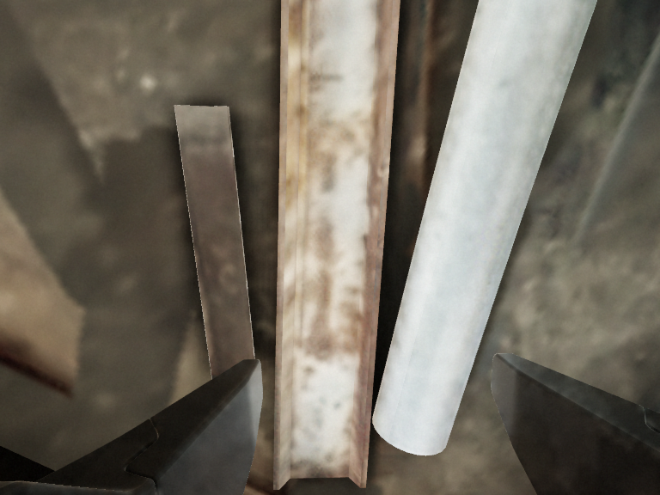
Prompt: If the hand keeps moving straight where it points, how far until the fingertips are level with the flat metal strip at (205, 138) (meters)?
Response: 0.075 metres

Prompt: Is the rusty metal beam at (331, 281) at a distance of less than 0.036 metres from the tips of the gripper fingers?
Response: No

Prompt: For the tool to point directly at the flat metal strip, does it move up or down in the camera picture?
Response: Up

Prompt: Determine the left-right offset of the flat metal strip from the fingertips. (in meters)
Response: Left: 0.059 metres

